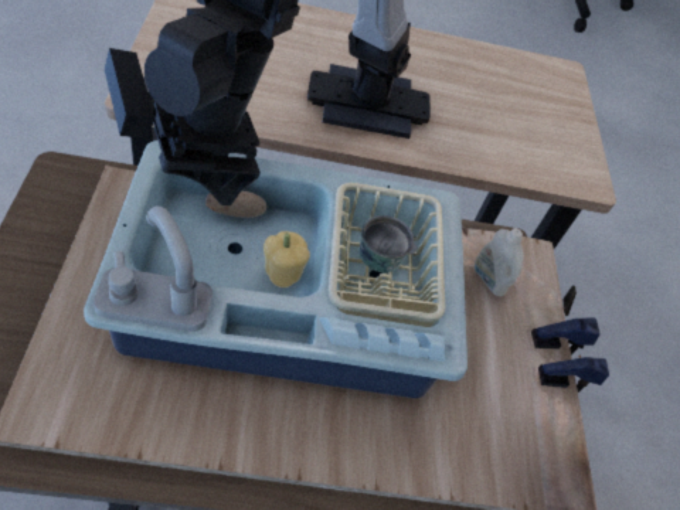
Q: How do point [369, 85] and the white bottle at [497, 264] compare, which is closer to the camera? Tell me briefly.
A: Pretty sure it's the white bottle at [497, 264].
Q: Work out how far the yellow dish rack at [361, 303] is from the camera's viewpoint. Tell me briefly.
A: The yellow dish rack at [361, 303] sits about 69.3 centimeters away.
Q: What depth would a depth sensor at the camera report for the yellow bell pepper at [278, 248]? Tell me briefly.
A: The camera is 72.7 centimeters from the yellow bell pepper at [278, 248].
Q: In this photo, does point [116, 313] lie less than 28 centimeters from the point the shot was taken from?
A: no
Q: The light blue toy sink at [197, 258] is how far from the camera? Tell me briefly.
A: Roughly 76.7 centimeters from the viewpoint.
